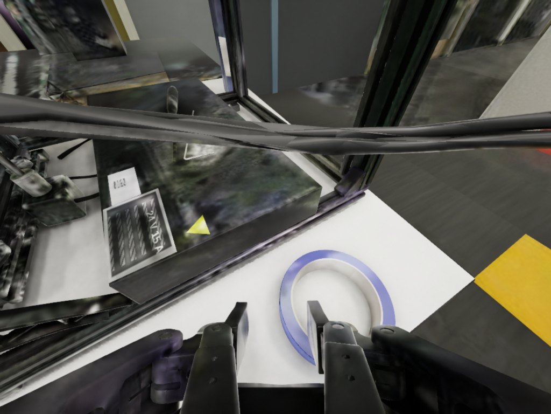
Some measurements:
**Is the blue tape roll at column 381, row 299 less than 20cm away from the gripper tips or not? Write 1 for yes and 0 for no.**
1

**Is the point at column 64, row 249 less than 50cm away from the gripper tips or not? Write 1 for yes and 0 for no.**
1

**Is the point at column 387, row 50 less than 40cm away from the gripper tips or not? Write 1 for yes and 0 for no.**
1

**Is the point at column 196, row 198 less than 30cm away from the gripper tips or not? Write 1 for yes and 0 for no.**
1

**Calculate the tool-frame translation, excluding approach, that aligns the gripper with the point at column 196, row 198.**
7.7cm left and 8.7cm up

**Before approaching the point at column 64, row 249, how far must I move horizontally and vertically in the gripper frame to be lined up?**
25.4cm left and 3.6cm up

